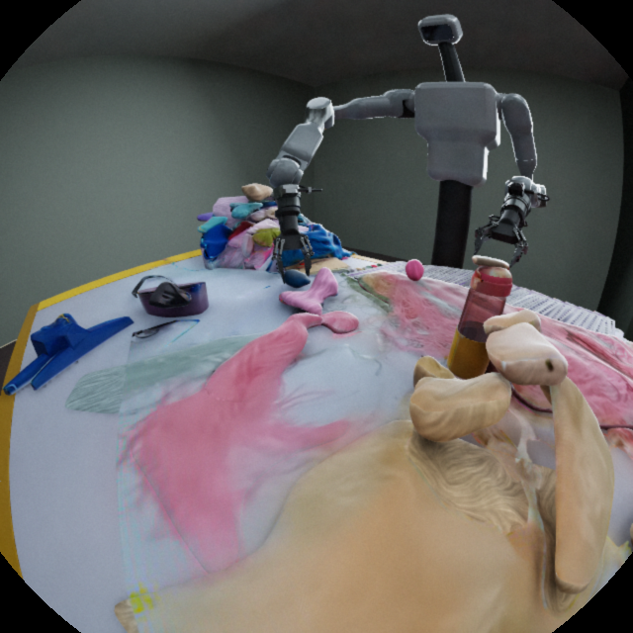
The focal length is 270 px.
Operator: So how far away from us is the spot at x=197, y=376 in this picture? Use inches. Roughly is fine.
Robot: ~16 inches
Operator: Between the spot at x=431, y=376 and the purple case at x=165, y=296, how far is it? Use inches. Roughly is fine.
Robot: ~21 inches
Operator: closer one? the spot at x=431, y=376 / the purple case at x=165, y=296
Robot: The spot at x=431, y=376
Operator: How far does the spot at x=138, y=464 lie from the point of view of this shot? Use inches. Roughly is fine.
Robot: ~10 inches
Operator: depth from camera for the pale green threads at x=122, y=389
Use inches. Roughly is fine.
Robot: ~14 inches
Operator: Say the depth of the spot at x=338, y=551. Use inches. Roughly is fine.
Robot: ~7 inches
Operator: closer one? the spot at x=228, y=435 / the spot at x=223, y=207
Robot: The spot at x=228, y=435
